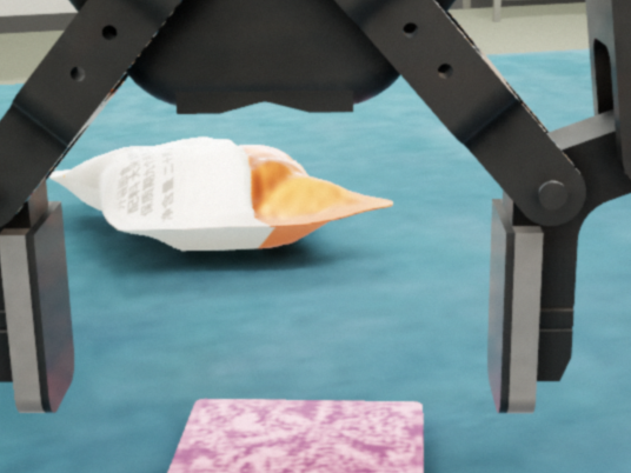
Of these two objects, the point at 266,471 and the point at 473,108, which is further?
the point at 266,471

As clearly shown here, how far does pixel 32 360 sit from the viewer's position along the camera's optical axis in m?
0.223

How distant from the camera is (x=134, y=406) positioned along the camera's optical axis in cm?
31.1

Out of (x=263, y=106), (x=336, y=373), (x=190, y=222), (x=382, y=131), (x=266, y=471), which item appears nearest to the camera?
(x=266, y=471)

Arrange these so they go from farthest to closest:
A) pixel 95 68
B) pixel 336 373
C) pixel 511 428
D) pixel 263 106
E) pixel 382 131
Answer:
pixel 263 106 > pixel 382 131 > pixel 336 373 > pixel 511 428 > pixel 95 68

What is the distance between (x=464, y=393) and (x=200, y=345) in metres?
0.081

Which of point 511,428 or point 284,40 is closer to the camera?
point 284,40

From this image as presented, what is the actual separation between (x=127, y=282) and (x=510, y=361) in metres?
0.202

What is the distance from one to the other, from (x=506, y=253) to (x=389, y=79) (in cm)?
3.8

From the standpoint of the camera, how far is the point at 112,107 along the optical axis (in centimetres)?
65.9

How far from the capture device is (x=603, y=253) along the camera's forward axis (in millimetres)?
413

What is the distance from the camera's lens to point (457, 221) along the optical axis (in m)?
0.451

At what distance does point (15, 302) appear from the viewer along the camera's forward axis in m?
0.220

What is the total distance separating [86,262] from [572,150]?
0.794 ft

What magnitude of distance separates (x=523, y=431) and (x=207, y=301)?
125 millimetres

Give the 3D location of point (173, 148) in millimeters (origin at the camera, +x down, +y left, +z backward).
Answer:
(-32, 52, -432)

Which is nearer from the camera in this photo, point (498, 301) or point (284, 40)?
point (284, 40)

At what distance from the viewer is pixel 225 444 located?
0.278 metres

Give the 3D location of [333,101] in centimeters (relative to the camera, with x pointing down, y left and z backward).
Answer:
(-2.4, -0.3, -20.8)

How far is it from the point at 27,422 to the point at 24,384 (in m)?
0.083

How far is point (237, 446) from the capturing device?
27.7cm

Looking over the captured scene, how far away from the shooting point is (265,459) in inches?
10.66

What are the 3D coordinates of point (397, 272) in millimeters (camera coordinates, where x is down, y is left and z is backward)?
(12, -28, -401)
